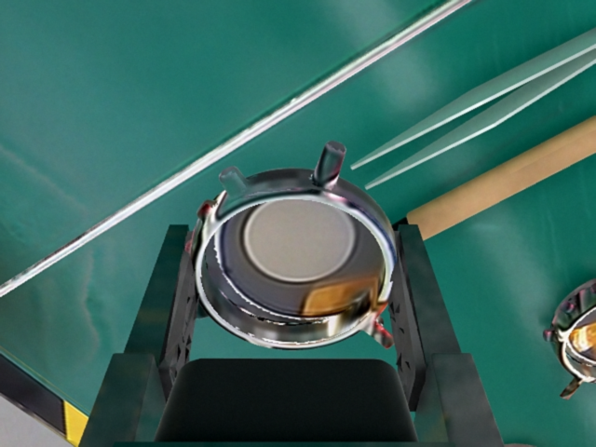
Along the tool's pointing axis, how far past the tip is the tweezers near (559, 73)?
Close to 4.1 centimetres.

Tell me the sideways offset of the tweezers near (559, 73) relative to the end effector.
It's 7.0 centimetres to the right.

